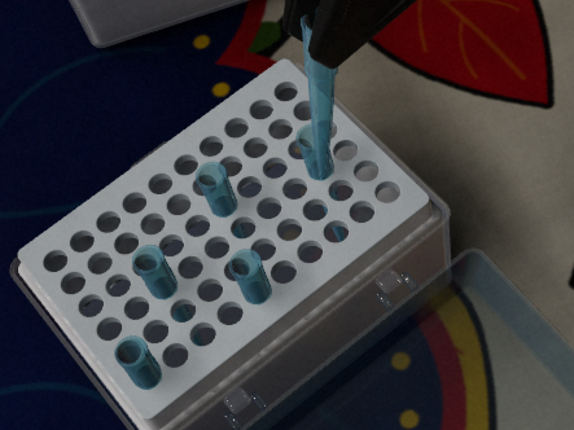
What depth would a depth sensor at the camera report for the surface at (x=362, y=171)? Round it.
Answer:
approximately 0.47 m
Say the depth of the surface at (x=494, y=80). Round it.
Answer:
approximately 0.50 m
Compared with the surface at (x=270, y=325), is the surface at (x=570, y=254) farther from the camera?
Answer:
yes
What's nearer the camera in this picture, the surface at (x=380, y=218) or the surface at (x=450, y=169)?
Answer:
the surface at (x=380, y=218)
How much distance separates the camera from the surface at (x=406, y=189)? Round it.
Answer:
approximately 0.42 m
